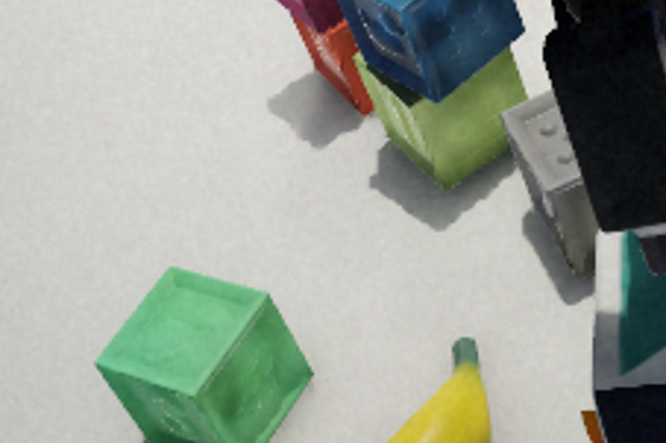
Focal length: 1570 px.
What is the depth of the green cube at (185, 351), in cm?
63.1
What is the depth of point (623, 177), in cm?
38.8
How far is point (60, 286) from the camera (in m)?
0.746
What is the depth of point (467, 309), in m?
0.655
